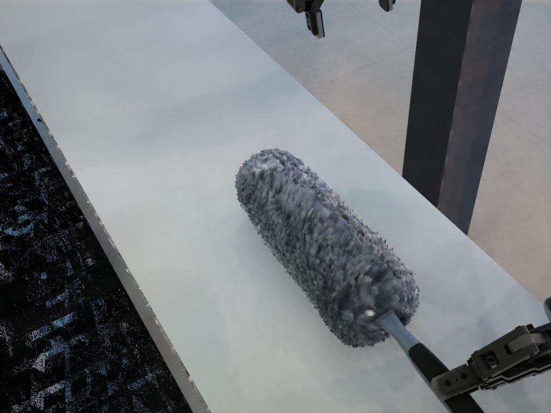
| how much farther point 397,200 is than the grey duster at 362,292 (centimeters) | 22.9 |
| point 493,115 observed depth (centimeters) | 152.3 |
| point 168,11/point 494,410 closer to camera | point 494,410 |
| foreground pick, point 433,402 vs point 242,143 | point 433,402 |
| depth to point 240,375 (centimeters) | 74.4 |
